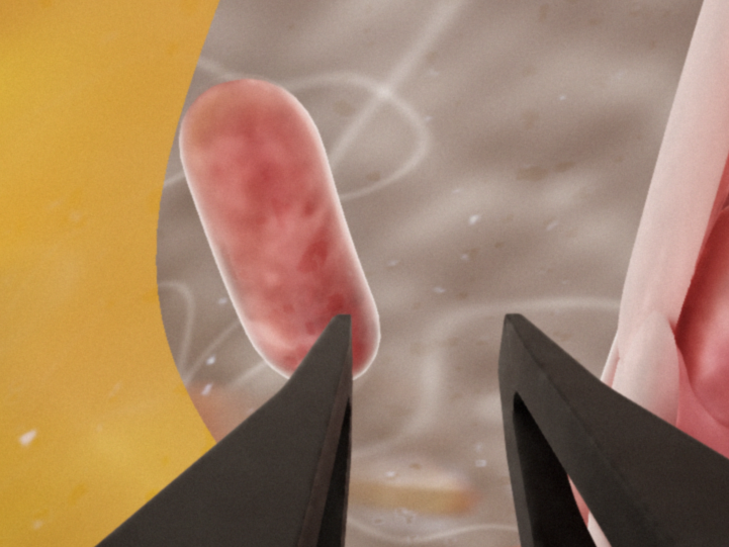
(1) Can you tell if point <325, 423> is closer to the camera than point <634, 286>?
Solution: Yes.
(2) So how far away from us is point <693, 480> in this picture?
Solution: 8 cm.
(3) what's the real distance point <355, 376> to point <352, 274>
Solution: 3 cm.
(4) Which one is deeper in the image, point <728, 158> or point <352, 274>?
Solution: Point <352, 274>.
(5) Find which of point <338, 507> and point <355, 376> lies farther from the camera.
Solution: Point <355, 376>.
